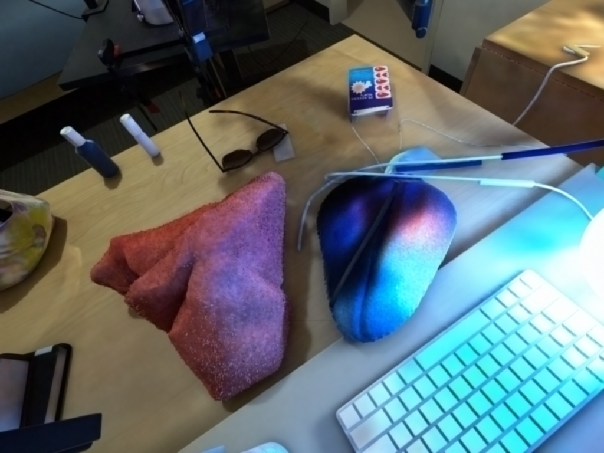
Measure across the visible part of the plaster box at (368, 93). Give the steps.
Actual size ≈ 7.4 cm
Edge pixels: (348, 95), (390, 92)
Size in the image = √((390 − 348)² + (95 − 92)²) = 42 px
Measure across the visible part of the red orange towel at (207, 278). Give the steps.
Actual size ≈ 21.1 cm
Edge pixels: (182, 217), (252, 385)
Size in the image = √((252 − 182)² + (385 − 217)²) = 182 px
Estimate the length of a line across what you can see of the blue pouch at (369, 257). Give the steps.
Actual size ≈ 15.1 cm
Edge pixels: (323, 264), (448, 246)
Size in the image = √((448 − 323)² + (264 − 246)²) = 126 px
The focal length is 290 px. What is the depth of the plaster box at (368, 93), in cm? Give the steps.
Depth = focal length × actual size ÷ size in the image = 290 × 7.4 ÷ 42 = 51.1 cm
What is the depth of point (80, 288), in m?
0.446
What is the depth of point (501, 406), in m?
0.276
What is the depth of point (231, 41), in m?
0.690
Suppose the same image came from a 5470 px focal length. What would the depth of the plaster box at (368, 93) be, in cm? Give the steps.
Depth = focal length × actual size ÷ size in the image = 5470 × 7.4 ÷ 42 = 963.8 cm
